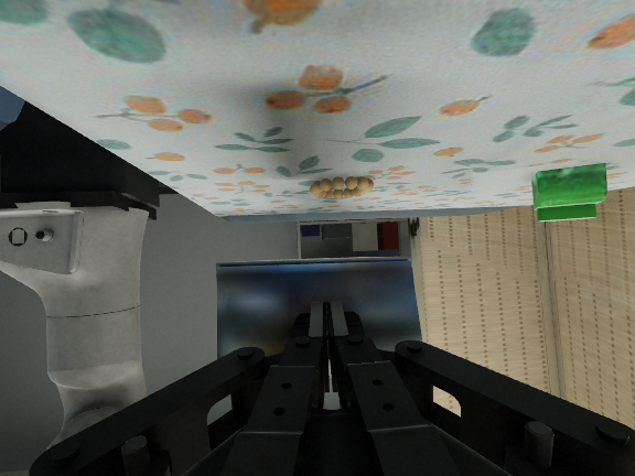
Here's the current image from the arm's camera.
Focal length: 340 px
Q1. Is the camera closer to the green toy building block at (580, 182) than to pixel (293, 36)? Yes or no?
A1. No

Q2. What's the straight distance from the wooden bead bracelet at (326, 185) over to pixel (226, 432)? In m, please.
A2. 0.302 metres

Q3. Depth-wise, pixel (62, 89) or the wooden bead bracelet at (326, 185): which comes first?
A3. Pixel (62, 89)

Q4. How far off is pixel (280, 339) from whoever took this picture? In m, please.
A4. 0.150 metres

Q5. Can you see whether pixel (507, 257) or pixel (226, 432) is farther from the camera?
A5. Pixel (507, 257)

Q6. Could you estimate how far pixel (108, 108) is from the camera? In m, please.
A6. 0.181 metres

